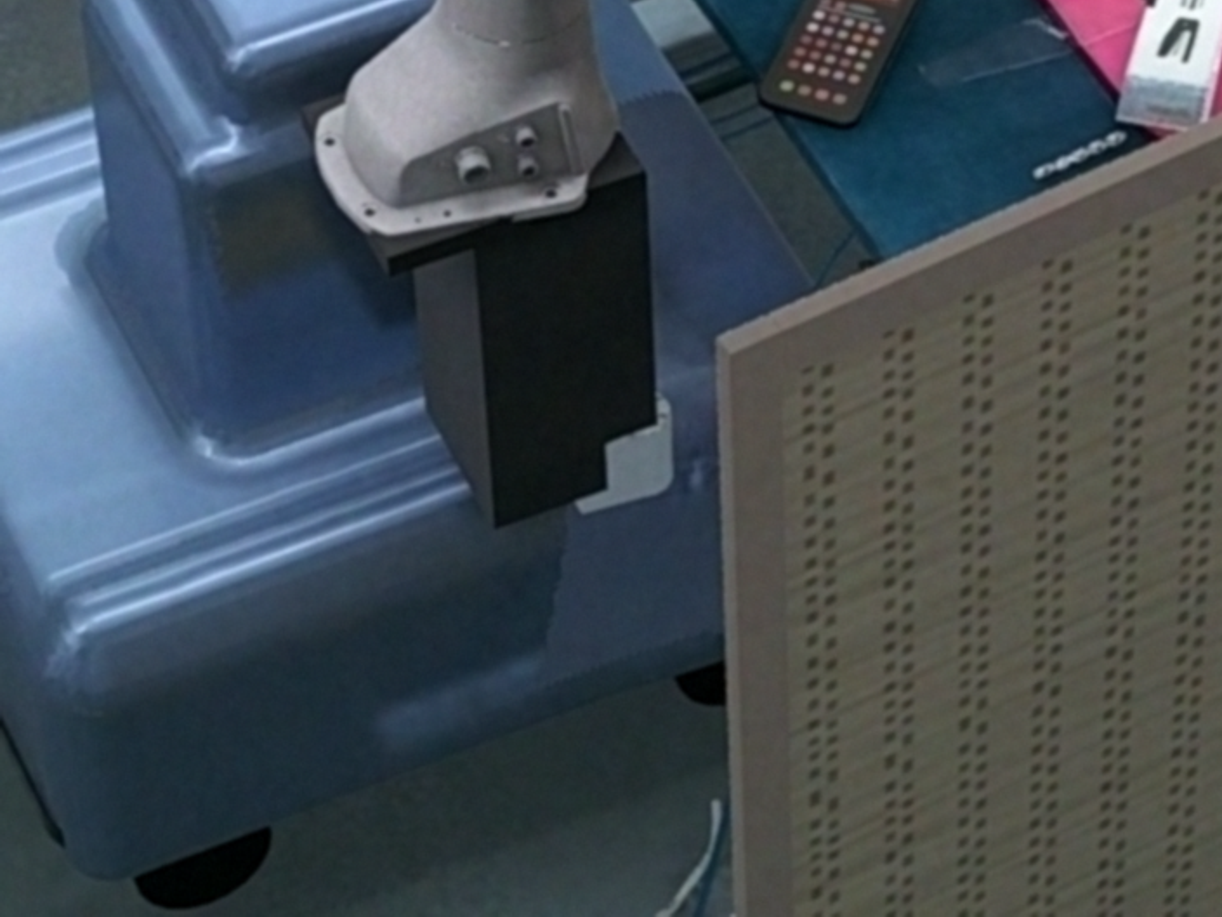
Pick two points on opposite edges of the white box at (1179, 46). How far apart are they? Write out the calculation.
True size: about 6.6 cm
Edge pixels: (1137, 36), (1221, 57)
Size in the image = sqrt((1221 - 1137)^2 + (57 - 36)^2) = 87 px
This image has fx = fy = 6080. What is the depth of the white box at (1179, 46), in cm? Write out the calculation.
Depth = focal length * true size / size in the image = 6080 * 6.6 / 87 = 461.2 cm
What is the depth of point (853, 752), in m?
3.371
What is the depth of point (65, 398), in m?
4.822
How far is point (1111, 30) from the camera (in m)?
4.605
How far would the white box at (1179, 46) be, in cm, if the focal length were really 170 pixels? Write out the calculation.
Depth = focal length * true size / size in the image = 170 * 6.6 / 87 = 12.9 cm
